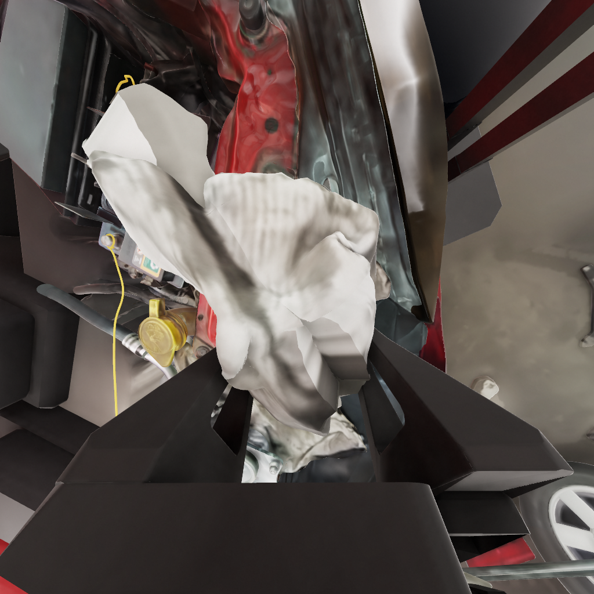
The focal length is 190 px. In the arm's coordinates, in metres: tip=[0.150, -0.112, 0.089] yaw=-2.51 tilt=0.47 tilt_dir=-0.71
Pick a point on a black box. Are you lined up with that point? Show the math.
Black box: at (104, 52)
Spot straight below the gripper: (314, 285)
Offset right in the picture ≈ -0.269 m
Offset up in the picture ≈ 0.310 m
Picture right, in the arm's axes = (cos(yaw), sin(yaw)) = (cos(-2.51), sin(-2.51)) = (-0.807, -0.590)
Picture up, in the arm's axes = (-sin(yaw), cos(yaw)) = (0.590, -0.807)
Move = offset right × picture right + offset up × picture up = -0.269 × (-0.807, -0.590) + 0.310 × (0.590, -0.807) = (0.400, -0.091) m
New position = tip + move = (0.150, -0.112) + (0.400, -0.091) = (0.550, -0.203) m
Distance to move = √(0.400² + (-0.091)²) = 0.410 m
Lined up (within 0.02 m)? 0.410 ≥ 0.02, so no
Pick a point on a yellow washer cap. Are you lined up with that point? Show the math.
Yellow washer cap: at (167, 358)
Spot straight below the gripper: (314, 285)
Offset right in the picture ≈ -0.195 m
Offset up in the picture ≈ -0.088 m
Picture right, in the arm's axes = (cos(yaw), sin(yaw)) = (cos(-2.51), sin(-2.51)) = (-0.807, -0.590)
Picture up, in the arm's axes = (-sin(yaw), cos(yaw)) = (0.590, -0.807)
Move = offset right × picture right + offset up × picture up = -0.195 × (-0.807, -0.590) + (-0.088) × (0.590, -0.807) = (0.105, 0.186) m
New position = tip + move = (0.150, -0.112) + (0.105, 0.186) = (0.255, 0.074) m
Distance to move = √(0.105² + 0.186²) = 0.214 m
Lined up (within 0.02 m)? 0.214 ≥ 0.02, so no
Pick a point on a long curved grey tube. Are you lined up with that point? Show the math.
Long curved grey tube: at (105, 289)
Spot straight below the gripper: (314, 285)
Offset right in the picture ≈ -0.382 m
Offset up in the picture ≈ -0.006 m
Picture right, in the arm's axes = (cos(yaw), sin(yaw)) = (cos(-2.51), sin(-2.51)) = (-0.807, -0.590)
Picture up, in the arm's axes = (-sin(yaw), cos(yaw)) = (0.590, -0.807)
Move = offset right × picture right + offset up × picture up = -0.382 × (-0.807, -0.590) + (-0.006) × (0.590, -0.807) = (0.305, 0.230) m
New position = tip + move = (0.150, -0.112) + (0.305, 0.230) = (0.455, 0.118) m
Distance to move = √(0.305² + 0.230²) = 0.382 m
Lined up (within 0.02 m)? 0.382 ≥ 0.02, so no
